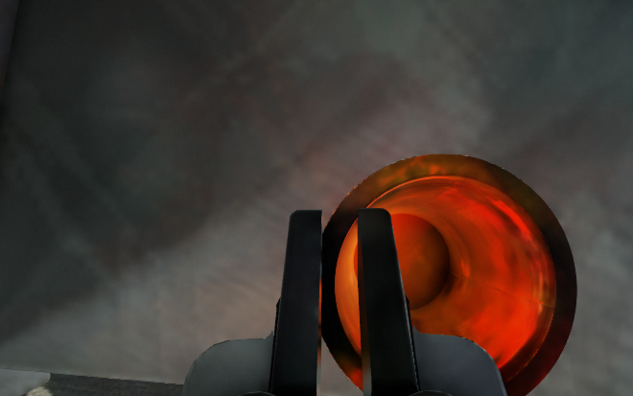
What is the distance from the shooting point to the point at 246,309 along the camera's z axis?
15.1 centimetres

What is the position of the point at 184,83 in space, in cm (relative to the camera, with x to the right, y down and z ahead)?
(-4.5, -4.0, 15.9)

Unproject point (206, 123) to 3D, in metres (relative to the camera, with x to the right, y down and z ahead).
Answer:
(-0.038, -0.026, 0.158)

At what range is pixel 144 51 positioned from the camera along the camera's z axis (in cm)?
16.1

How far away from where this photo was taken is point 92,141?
0.518 ft

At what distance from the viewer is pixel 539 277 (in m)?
0.093

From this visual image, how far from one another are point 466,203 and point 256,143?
0.077 m

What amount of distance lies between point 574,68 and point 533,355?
11.5 centimetres

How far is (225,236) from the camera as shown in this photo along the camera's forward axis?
0.505 ft

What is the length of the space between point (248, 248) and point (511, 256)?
3.29 inches

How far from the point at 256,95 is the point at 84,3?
6.9 cm

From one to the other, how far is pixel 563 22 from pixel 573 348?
0.113 metres

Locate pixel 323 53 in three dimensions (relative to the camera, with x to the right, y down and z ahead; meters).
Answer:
(0.003, -0.051, 0.160)

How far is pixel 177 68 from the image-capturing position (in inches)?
6.30

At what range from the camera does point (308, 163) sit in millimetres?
156

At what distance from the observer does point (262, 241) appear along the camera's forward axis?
154 mm

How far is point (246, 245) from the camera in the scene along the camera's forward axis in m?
0.153
